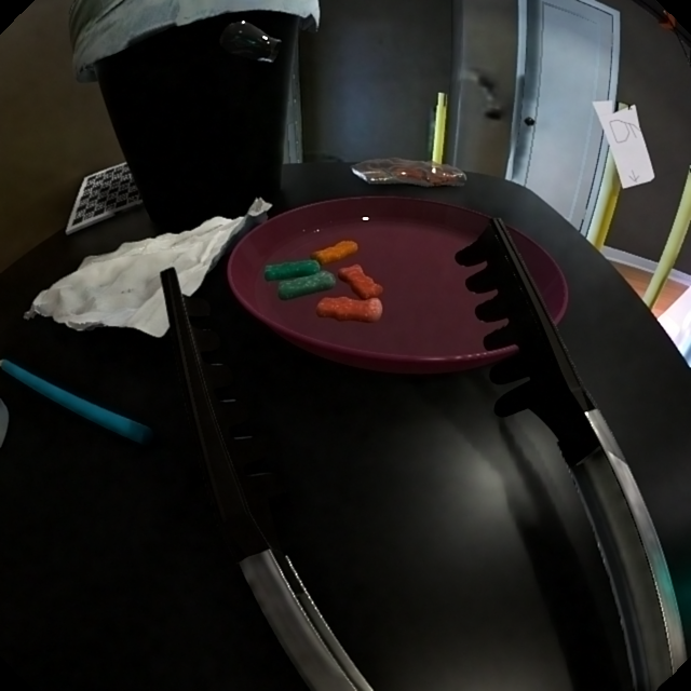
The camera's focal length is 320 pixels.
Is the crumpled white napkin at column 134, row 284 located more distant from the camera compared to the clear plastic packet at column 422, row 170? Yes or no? no
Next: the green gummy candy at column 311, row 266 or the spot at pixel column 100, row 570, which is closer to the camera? spot at pixel column 100, row 570
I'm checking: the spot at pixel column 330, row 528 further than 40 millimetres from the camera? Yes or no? yes
